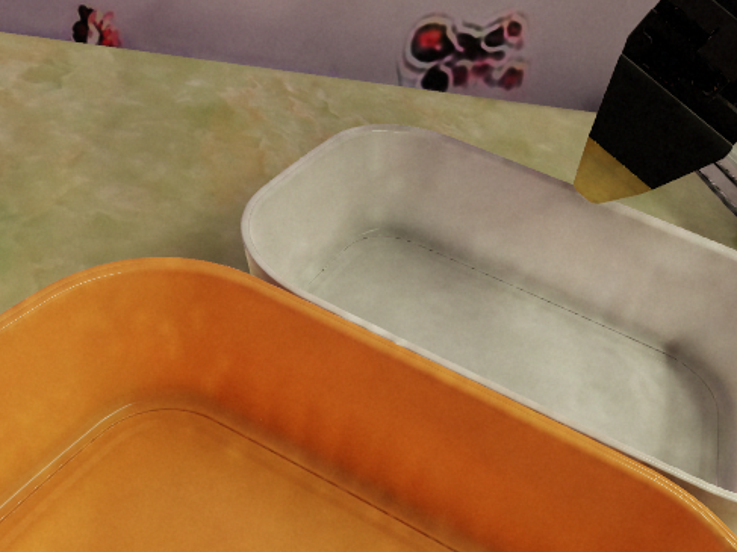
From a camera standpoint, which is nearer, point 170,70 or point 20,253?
point 20,253

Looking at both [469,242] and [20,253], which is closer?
[20,253]

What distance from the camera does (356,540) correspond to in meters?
0.252

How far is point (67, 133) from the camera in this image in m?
0.428

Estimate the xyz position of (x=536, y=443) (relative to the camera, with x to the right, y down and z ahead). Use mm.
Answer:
(55, 55, 229)

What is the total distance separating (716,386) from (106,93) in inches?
16.43

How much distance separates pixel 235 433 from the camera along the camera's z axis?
276 mm

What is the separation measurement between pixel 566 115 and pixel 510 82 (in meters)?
0.090

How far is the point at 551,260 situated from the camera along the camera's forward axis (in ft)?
1.230

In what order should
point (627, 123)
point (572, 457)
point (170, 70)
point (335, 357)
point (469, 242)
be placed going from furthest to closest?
1. point (170, 70)
2. point (469, 242)
3. point (627, 123)
4. point (335, 357)
5. point (572, 457)

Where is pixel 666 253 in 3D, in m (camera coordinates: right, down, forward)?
(0.152, -0.012, 0.350)

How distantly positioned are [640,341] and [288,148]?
25.1 centimetres

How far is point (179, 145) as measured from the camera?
0.442 metres

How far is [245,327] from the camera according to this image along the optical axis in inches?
10.23

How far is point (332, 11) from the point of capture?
60.6 centimetres

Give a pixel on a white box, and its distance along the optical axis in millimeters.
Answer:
(621,321), 373 millimeters

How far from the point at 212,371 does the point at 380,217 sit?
0.157 meters

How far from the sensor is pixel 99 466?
25.6 centimetres
